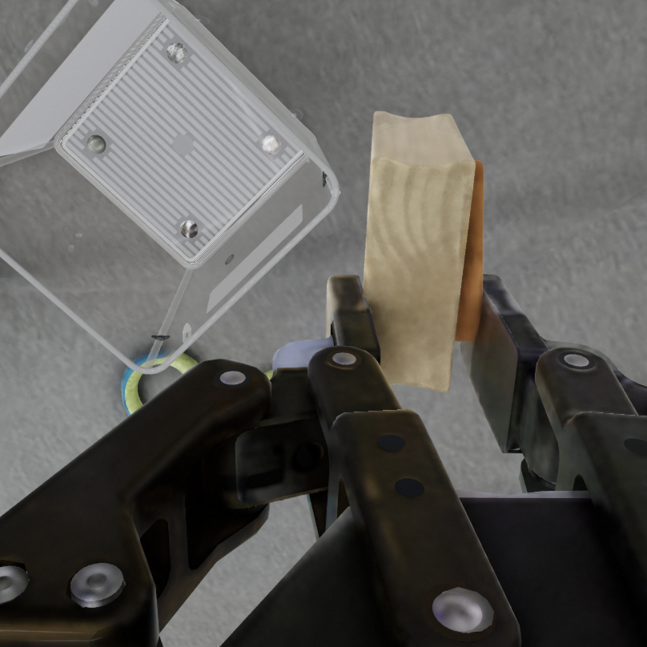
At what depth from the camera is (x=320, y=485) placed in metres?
0.128

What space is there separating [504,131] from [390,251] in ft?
0.562

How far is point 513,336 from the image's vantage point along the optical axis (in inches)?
5.54

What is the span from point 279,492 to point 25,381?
0.884 ft

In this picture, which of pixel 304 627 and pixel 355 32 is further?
pixel 355 32

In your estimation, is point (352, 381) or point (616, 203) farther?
point (616, 203)

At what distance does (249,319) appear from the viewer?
0.339 metres

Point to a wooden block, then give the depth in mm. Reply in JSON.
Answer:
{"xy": [409, 164], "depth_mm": 142}

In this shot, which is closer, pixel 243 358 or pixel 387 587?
pixel 387 587

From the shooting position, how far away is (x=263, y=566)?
39.7 cm

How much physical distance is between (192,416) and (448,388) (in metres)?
0.070

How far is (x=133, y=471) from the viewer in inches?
3.83

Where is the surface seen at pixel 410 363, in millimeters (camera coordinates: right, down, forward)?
(18, 8, 160)

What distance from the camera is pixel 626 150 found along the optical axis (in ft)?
0.980

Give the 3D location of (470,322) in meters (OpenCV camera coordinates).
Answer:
(0.031, 0.000, 0.160)

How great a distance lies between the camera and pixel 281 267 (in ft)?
1.075

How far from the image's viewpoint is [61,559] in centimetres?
8.3

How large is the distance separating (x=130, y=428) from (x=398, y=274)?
0.067 m
